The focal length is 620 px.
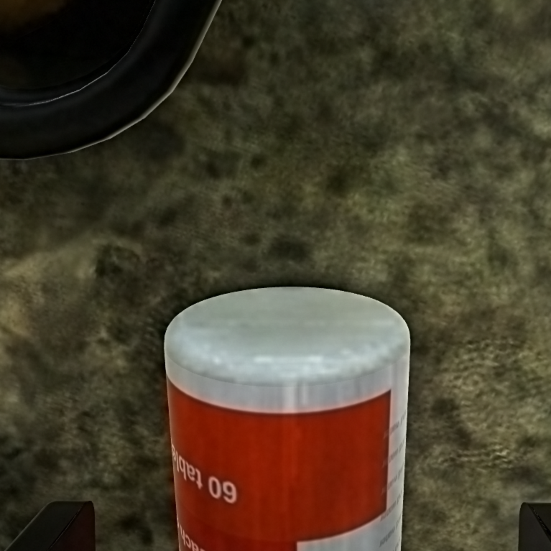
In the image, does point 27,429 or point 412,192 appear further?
point 27,429

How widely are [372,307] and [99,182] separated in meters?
0.070

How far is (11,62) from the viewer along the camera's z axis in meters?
0.123

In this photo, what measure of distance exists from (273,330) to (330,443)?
2.4 centimetres

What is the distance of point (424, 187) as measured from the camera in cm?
14.3

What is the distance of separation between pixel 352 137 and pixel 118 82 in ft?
0.194

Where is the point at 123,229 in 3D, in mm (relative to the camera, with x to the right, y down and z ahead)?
(-36, -11, 151)

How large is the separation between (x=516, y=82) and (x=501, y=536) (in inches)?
4.69

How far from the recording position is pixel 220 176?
0.479 ft

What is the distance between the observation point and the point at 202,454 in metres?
0.114

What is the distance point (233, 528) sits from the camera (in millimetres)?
114

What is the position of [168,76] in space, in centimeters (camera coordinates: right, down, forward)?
(-1.7, -3.1, 10.0)

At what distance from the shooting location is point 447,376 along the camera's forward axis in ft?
0.510

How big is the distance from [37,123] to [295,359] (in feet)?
0.187

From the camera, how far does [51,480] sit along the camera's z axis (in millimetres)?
171

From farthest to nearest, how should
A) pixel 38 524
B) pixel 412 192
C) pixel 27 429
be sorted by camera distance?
pixel 27 429, pixel 412 192, pixel 38 524

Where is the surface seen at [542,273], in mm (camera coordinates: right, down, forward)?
(64, -1, 147)

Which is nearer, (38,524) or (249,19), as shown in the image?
(38,524)

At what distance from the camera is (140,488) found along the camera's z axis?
0.556ft

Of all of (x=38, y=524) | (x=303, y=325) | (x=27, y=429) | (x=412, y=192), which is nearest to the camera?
(x=38, y=524)

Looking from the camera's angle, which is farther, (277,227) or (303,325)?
(277,227)

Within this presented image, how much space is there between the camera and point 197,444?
4.51 inches
